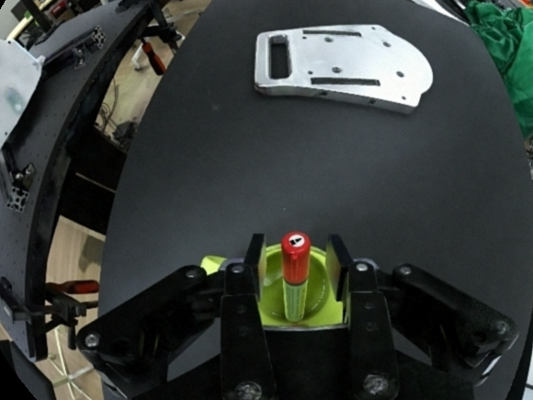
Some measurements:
Distance from the fingertips to the marker seen at (293, 316): ninety-six millimetres.
For the tool tip to get to the silver metal plate seen at (336, 74), move it sixty-two millimetres to the right, one hundred fifty-four millimetres up and one hundred eighty-two millimetres forward.
I can touch the spot at pixel (504, 243) with my fingertips by moving three hundred twenty-six millimetres to the right, seventy-one millimetres down and eighty-one millimetres forward.
Seen from the wrist camera, the spot at pixel (116, 224) is offset from the fingertips by two hundred thirty-three millimetres to the left.
In the photo, the spot at pixel (424, 130) is found to the right of the gripper.
